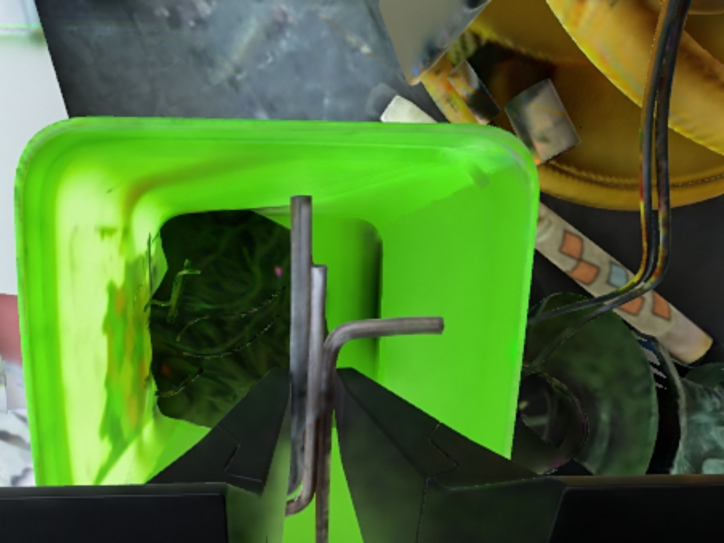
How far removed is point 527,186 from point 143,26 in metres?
0.179

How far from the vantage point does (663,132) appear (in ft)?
0.418

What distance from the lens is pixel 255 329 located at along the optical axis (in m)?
0.177

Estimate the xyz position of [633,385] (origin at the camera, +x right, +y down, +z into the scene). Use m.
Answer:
(0.098, 0.045, 0.186)

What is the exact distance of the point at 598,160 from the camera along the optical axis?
227mm

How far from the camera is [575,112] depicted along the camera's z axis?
0.732 ft

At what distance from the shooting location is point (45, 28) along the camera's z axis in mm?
194

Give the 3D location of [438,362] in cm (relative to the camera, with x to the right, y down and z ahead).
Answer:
(2.3, 3.2, 15.7)

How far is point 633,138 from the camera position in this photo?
0.753 feet

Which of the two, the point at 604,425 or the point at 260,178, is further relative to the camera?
the point at 604,425

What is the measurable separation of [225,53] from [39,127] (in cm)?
8.3

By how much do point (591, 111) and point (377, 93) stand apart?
0.089m

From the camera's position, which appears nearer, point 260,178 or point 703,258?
point 260,178

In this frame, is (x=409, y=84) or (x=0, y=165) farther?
(x=409, y=84)

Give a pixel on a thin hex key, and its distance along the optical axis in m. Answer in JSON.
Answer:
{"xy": [317, 348], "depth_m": 0.099}

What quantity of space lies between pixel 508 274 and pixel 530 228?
0.042 feet

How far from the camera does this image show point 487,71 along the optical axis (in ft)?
0.701

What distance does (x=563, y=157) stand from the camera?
22.4 centimetres
